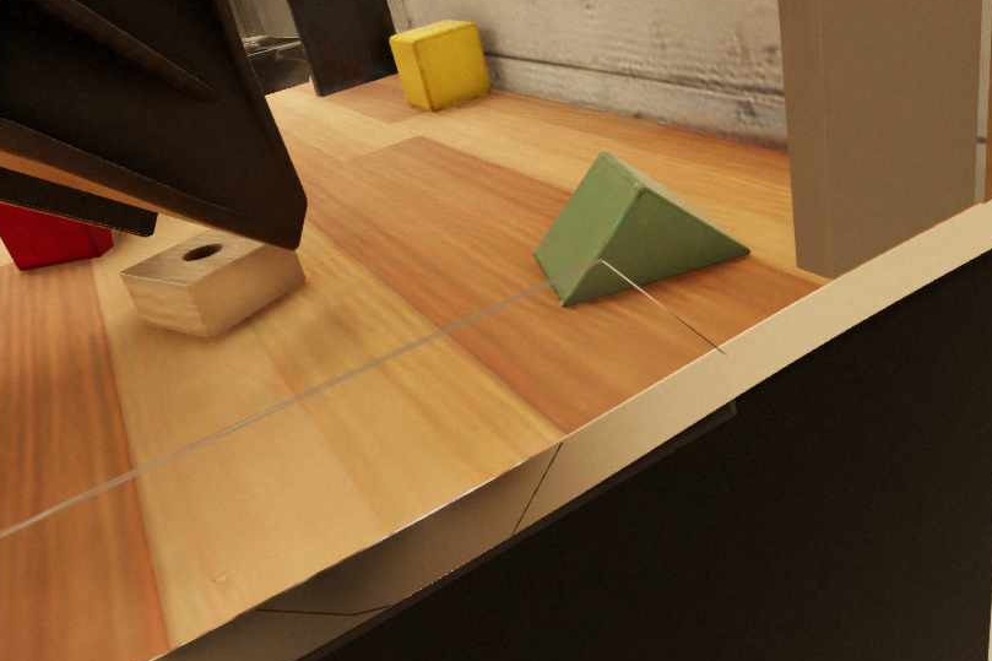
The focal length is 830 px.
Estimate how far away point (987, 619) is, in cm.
22.7
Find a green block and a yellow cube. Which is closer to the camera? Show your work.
Green block: at (616, 228), depth ~ 16.0 cm
Yellow cube: at (444, 71), depth ~ 33.2 cm
Comparison: 16.0 < 33.2
Closer to the camera: green block
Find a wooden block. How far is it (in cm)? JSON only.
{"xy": [163, 285], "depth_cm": 18.7}
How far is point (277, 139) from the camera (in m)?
0.172
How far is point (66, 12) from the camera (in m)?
0.123
